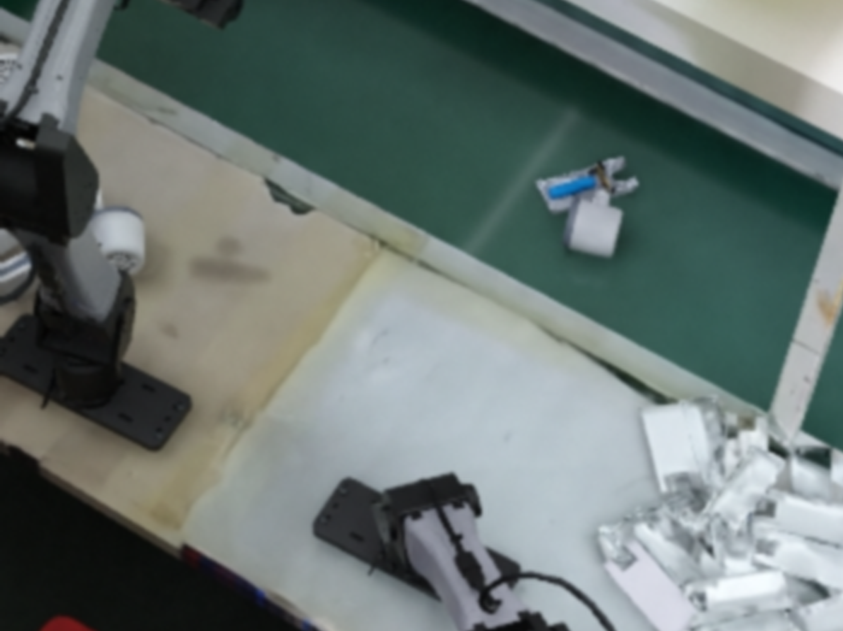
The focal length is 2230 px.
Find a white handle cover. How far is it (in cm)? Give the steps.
Pixel: (673, 620)
Endpoints: (630, 566), (686, 630)
Apparent size = √((686 - 630)² + (630 - 566)²) = 85 px
Actual size ≈ 8.4 cm
Distance from the camera = focal length × actual size / apparent size = 2230 × 8.4 / 85 = 220.4 cm
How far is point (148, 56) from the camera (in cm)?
246.5
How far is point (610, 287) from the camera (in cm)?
237.8
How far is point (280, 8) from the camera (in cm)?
252.3
